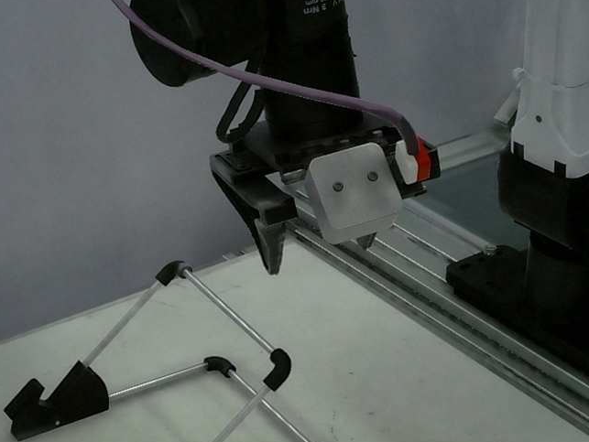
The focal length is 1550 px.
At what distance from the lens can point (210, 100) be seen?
1.30m

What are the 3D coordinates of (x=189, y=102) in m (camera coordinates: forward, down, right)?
(1.287, -0.099, -0.087)

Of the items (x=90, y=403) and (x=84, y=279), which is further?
(x=84, y=279)

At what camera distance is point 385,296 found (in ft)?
4.20

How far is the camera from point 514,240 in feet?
4.33

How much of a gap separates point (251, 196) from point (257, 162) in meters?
0.05

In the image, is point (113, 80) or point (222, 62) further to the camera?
point (113, 80)

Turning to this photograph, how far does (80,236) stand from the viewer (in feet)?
4.18

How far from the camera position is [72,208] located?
4.127 feet

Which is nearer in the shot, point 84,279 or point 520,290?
point 520,290

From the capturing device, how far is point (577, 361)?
1148 millimetres

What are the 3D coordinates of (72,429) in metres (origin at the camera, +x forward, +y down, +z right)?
(1.069, 0.143, -0.152)

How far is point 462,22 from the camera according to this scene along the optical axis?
1447mm

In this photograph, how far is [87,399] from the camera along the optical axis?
1074 millimetres

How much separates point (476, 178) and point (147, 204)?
31.3 cm

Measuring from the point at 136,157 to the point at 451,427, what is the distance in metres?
0.37

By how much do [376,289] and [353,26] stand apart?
0.791 ft
